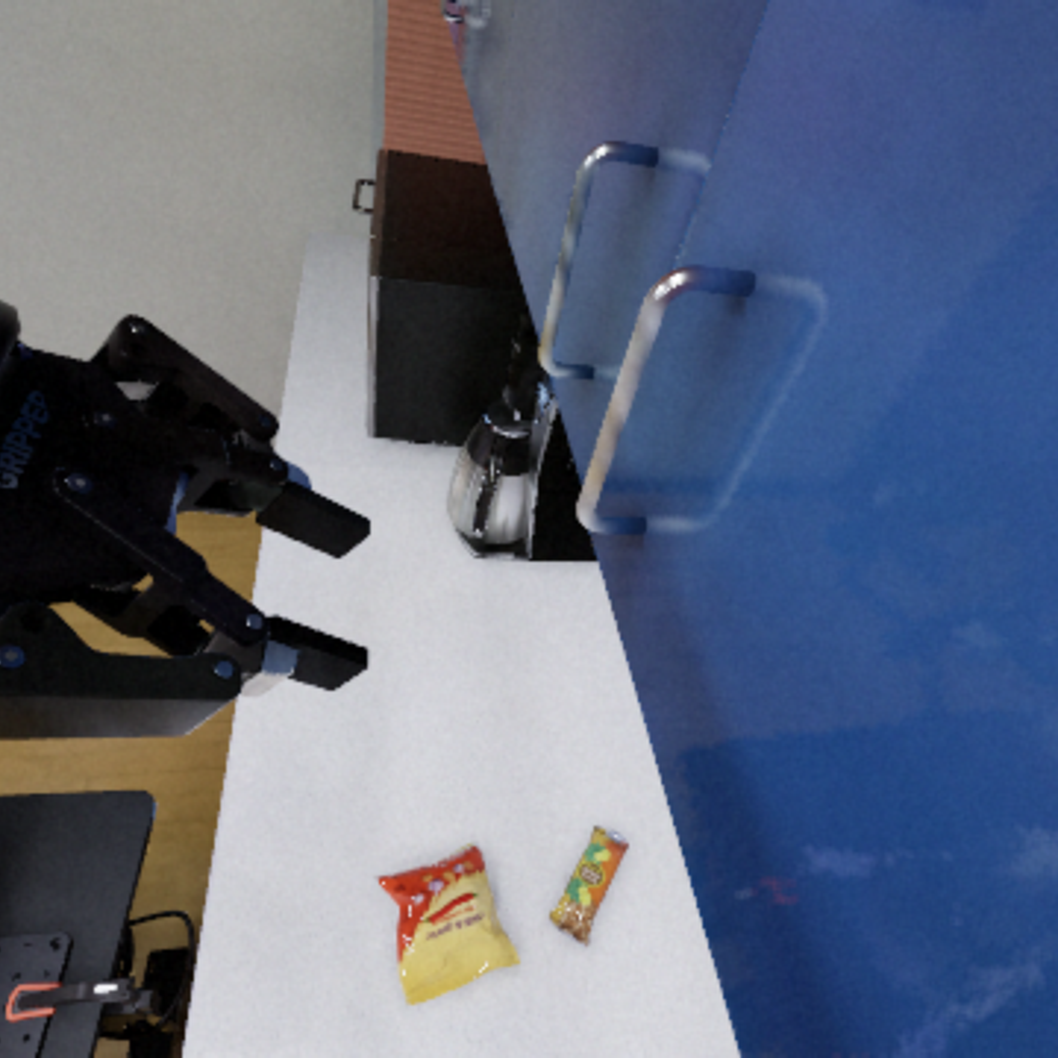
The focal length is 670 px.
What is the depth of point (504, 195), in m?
0.565
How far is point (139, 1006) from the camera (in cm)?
69.6
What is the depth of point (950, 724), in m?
0.128
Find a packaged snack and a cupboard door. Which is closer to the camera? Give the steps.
Packaged snack: pixel (586, 874), depth ≈ 74.6 cm
Cupboard door: pixel (492, 19), depth ≈ 63.8 cm
Depths: 63.8 < 74.6
Closer to the camera: cupboard door
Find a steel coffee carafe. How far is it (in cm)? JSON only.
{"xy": [486, 489], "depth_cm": 93.8}
